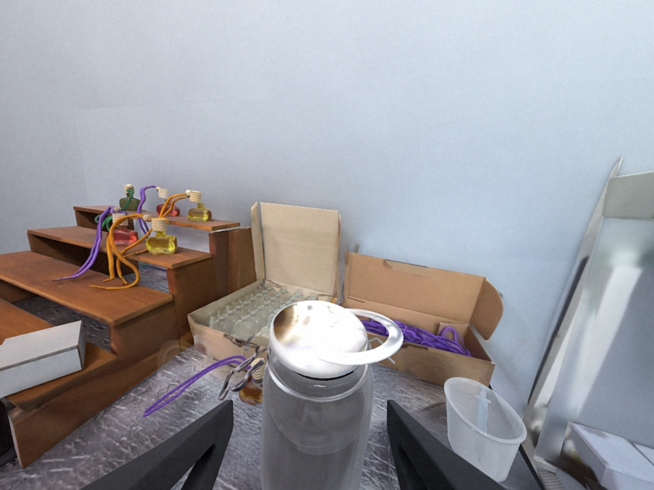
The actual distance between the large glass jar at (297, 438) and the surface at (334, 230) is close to 33.1 cm.
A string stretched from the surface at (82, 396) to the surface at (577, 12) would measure 84.7 cm.
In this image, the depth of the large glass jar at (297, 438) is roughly 14.8 cm.
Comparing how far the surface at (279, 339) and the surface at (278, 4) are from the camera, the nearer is the surface at (279, 339).
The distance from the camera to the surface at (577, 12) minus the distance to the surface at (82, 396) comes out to 6.6 cm.
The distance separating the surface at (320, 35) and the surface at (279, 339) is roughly 55.8 cm.
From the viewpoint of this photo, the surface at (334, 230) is 42.6 cm away.
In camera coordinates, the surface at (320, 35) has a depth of 40.5 cm.
